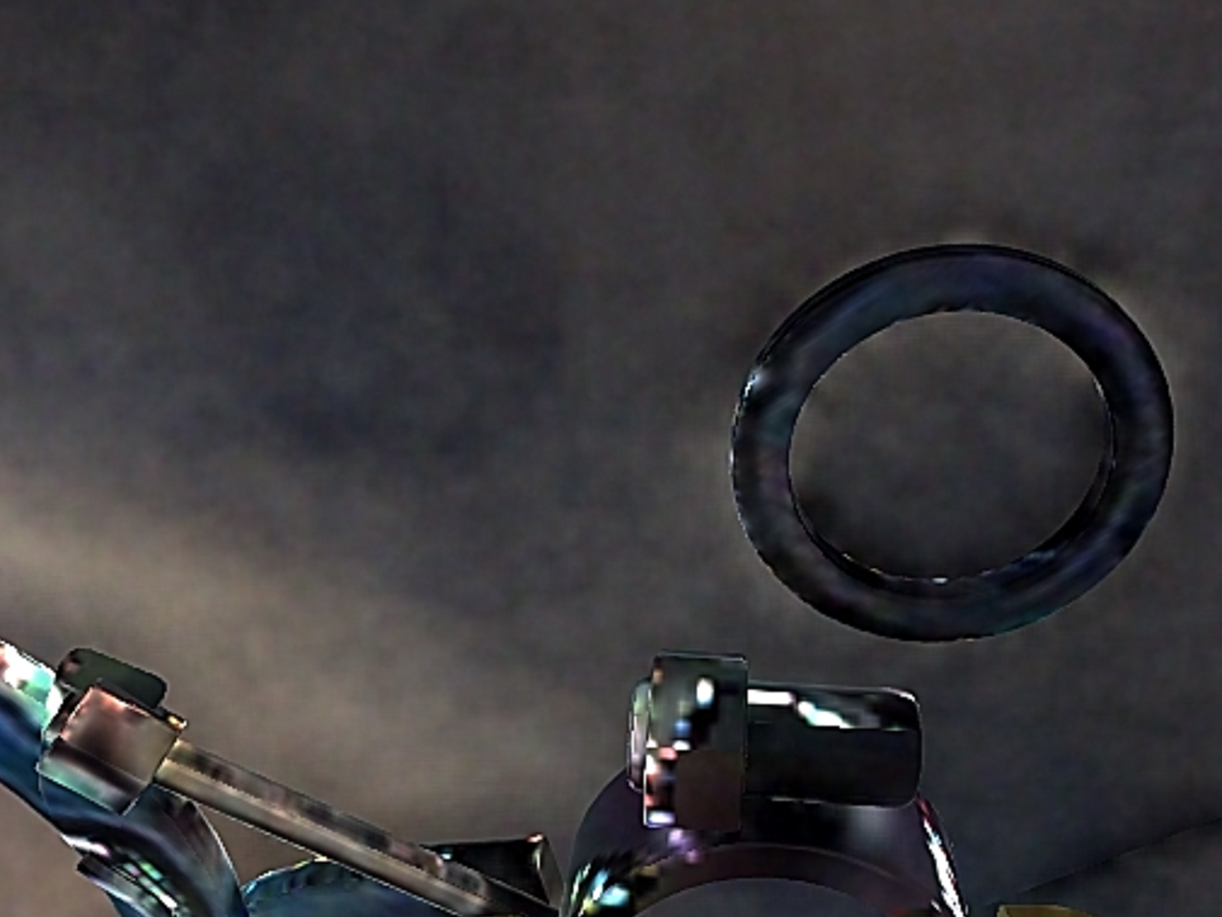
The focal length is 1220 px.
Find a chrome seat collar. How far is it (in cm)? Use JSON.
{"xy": [811, 797], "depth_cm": 8.2}
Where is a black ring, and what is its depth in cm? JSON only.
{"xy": [901, 610], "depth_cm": 13.7}
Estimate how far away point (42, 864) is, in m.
0.163
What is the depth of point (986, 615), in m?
0.138
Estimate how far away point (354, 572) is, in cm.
14.2
